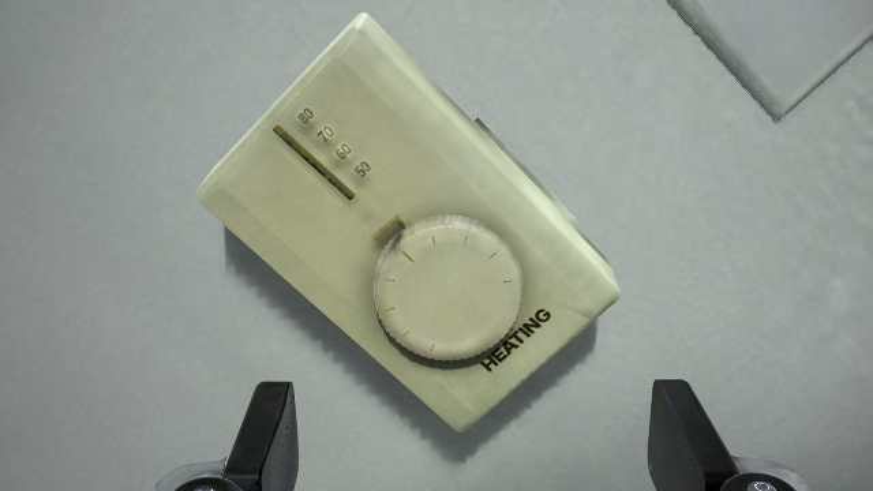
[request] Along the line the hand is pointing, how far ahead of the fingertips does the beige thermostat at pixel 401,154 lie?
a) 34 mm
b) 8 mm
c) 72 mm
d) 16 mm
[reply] c
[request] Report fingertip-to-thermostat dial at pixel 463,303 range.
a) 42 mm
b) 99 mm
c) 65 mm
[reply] c
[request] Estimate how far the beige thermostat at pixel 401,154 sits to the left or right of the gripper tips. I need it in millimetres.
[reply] Left: 18 mm.
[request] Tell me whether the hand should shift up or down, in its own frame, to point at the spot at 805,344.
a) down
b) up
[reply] a
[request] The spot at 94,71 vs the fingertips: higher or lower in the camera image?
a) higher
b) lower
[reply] a
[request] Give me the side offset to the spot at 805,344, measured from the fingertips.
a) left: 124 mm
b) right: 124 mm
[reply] b
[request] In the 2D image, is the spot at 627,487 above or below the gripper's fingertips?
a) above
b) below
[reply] b
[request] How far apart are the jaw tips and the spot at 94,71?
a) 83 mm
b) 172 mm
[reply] b
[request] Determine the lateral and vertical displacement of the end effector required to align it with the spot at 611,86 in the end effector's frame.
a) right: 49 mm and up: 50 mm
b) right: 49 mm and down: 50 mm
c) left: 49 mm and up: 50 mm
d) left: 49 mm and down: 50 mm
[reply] a
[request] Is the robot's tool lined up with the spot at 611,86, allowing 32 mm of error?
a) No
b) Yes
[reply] a
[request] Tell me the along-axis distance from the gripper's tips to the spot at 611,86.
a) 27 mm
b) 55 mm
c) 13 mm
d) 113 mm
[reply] d
